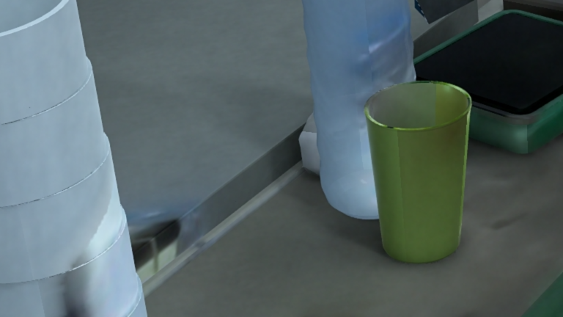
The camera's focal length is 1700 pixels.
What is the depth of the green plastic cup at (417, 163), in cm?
123.6
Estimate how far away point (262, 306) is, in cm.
121.7
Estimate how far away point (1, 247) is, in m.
0.903
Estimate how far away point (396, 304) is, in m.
1.200
